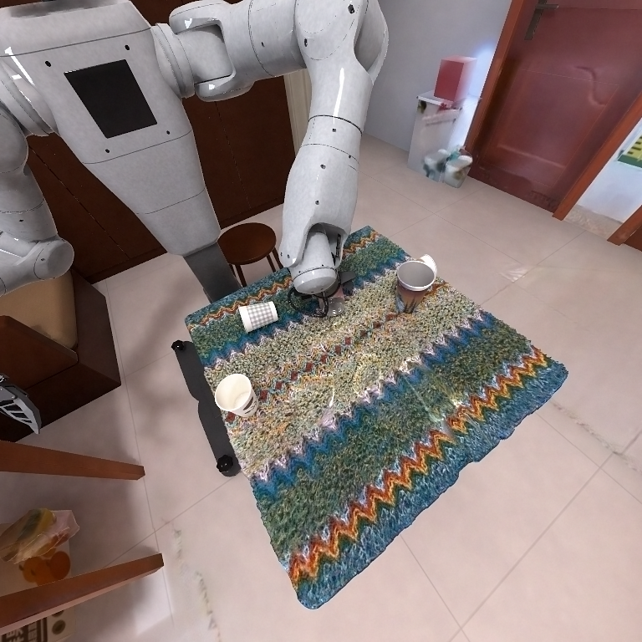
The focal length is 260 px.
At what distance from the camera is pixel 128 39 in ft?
1.265

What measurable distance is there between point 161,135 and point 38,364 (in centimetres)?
120.6

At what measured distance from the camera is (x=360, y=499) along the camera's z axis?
463 millimetres

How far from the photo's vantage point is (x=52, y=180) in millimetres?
1430

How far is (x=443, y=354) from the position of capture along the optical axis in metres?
0.609

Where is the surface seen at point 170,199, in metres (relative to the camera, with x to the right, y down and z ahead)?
(-0.327, -0.265, 0.560)

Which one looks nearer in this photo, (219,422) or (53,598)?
(53,598)

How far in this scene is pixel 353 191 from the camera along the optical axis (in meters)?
0.399

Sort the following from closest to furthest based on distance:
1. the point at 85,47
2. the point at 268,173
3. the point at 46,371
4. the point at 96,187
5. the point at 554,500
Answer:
the point at 85,47, the point at 554,500, the point at 46,371, the point at 96,187, the point at 268,173

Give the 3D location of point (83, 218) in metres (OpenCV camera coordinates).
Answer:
(-1.491, -0.642, 1.611)

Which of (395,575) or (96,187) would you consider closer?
(395,575)

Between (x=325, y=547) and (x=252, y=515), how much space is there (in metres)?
0.771

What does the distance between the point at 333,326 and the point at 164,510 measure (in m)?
1.098

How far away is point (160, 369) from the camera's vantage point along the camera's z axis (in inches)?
56.84

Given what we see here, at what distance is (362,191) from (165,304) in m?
1.873

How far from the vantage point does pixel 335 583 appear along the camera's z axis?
40.3cm

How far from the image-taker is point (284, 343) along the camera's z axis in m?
0.662
